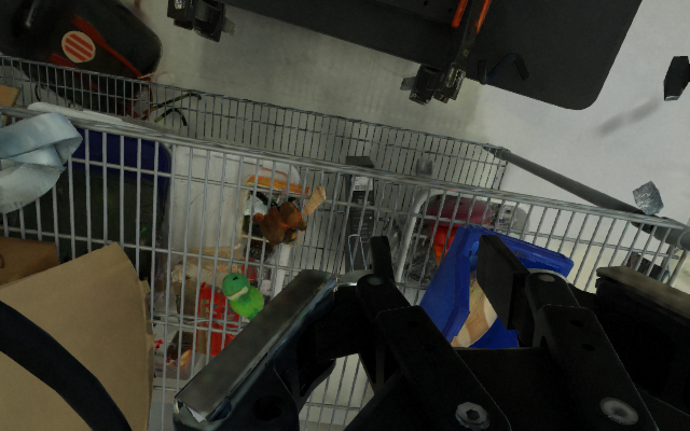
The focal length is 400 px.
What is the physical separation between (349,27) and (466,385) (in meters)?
0.404

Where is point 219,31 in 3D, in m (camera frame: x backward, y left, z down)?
(-0.481, 0.150, -0.220)

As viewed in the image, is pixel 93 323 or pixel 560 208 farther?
pixel 560 208

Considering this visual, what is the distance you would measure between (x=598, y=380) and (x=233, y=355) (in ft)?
0.238

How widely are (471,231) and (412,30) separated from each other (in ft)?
0.736

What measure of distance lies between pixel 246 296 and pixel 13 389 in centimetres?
24.9

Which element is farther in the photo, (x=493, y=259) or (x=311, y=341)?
(x=493, y=259)

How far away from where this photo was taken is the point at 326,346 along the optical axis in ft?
0.390

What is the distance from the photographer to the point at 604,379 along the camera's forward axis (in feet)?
0.253

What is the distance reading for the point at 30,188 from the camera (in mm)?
480

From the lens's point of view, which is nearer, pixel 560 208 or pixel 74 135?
pixel 74 135

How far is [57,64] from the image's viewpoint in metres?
1.000

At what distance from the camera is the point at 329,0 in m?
0.403

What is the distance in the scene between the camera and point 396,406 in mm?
80

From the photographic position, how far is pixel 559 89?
44.3 cm

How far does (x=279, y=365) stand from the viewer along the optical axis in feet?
0.307

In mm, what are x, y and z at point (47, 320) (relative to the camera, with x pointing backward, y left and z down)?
(-436, 322, 114)

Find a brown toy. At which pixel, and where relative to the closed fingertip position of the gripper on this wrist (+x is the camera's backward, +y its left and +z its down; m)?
(292,218), offset (-0.318, 0.100, -0.014)

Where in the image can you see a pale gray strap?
(36, 174)
